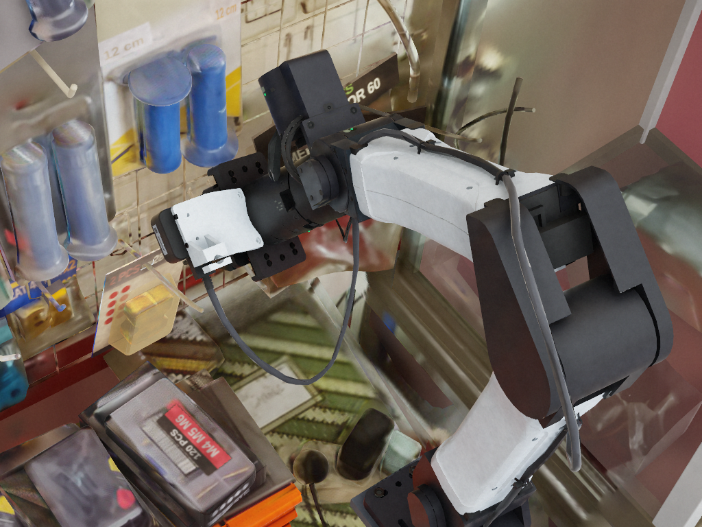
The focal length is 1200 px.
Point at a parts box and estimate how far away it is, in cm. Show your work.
Position in the image: (192, 482)
Edges: (130, 399), (234, 503)
Span in pixels = √((234 − 130)² + (503 − 399)²) = 147 px
True span ≈ 12.3 cm
Distance from the camera = focal length × true span ÷ span in pixels = 1200 × 12.3 ÷ 147 = 100.4 cm
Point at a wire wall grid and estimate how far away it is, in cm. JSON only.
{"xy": [151, 200], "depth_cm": 108.5}
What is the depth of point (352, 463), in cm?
120.0
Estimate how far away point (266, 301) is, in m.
1.392
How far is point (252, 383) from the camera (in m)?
1.325
